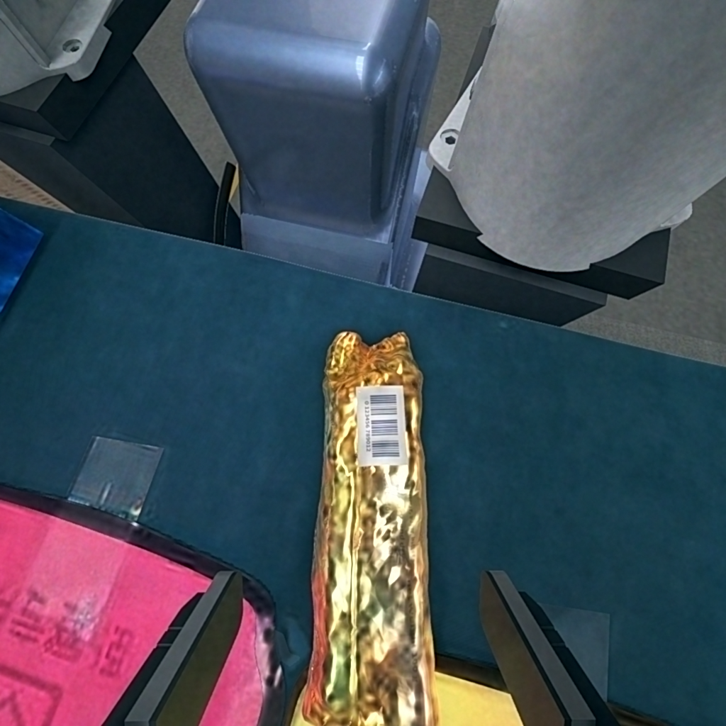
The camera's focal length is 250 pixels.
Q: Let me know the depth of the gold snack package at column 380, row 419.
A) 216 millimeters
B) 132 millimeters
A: B)
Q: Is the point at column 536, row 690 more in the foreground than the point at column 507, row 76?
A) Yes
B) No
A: A)
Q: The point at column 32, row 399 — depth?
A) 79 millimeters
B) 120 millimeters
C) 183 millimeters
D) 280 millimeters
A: C)
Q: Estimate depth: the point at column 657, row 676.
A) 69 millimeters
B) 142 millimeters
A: B)
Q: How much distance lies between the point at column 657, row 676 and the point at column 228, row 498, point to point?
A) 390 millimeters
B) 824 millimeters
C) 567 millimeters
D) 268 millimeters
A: D)
